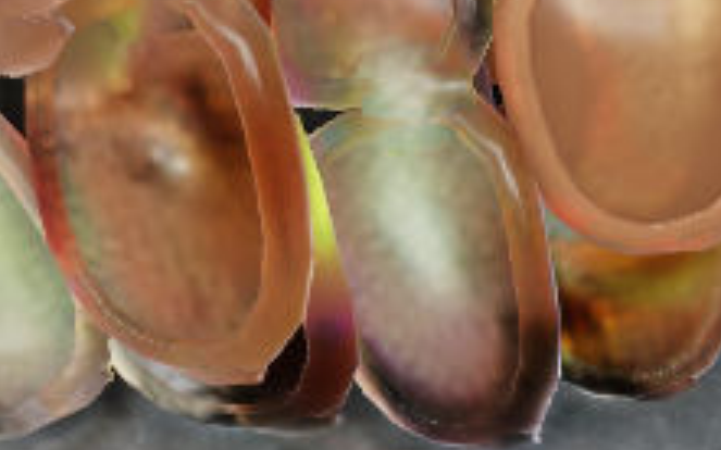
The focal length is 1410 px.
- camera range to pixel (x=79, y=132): 18.7 cm
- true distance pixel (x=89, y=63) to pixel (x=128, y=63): 0.7 cm
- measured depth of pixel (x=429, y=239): 20.8 cm
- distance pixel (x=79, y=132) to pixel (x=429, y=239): 5.4 cm
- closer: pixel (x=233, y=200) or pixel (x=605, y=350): Pixel (x=233, y=200)
